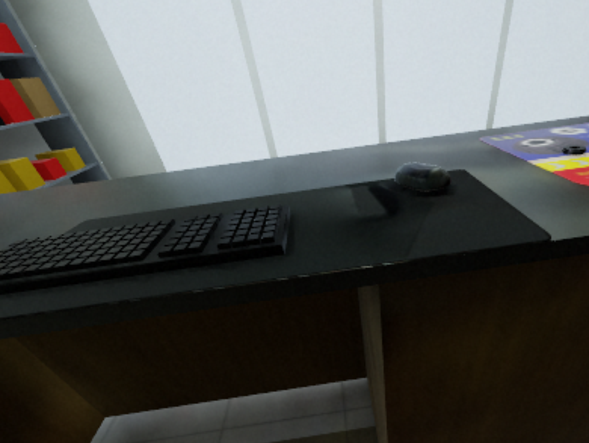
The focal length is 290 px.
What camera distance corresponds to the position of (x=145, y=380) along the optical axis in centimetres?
128.1

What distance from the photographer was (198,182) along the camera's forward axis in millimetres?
801

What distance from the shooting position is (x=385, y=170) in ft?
2.112

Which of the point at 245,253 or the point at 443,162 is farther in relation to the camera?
the point at 443,162

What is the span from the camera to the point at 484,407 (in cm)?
47.0

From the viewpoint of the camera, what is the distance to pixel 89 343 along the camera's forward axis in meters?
1.195

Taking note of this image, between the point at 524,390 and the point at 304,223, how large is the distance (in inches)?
20.93

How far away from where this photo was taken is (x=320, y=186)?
2.031 ft

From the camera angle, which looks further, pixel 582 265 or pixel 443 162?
pixel 443 162

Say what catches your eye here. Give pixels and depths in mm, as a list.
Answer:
- keyboard [77, 254]: 459 mm

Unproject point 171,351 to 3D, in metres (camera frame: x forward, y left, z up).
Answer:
(1.198, 0.465, -0.523)

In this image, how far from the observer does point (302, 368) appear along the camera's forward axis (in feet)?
3.984

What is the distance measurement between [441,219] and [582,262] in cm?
19.6

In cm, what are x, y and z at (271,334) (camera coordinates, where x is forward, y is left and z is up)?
(113.5, 7.8, -45.2)

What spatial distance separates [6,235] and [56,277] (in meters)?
0.343

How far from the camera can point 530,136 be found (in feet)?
2.220

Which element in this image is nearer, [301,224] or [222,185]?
[301,224]

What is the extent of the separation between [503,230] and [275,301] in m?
0.846
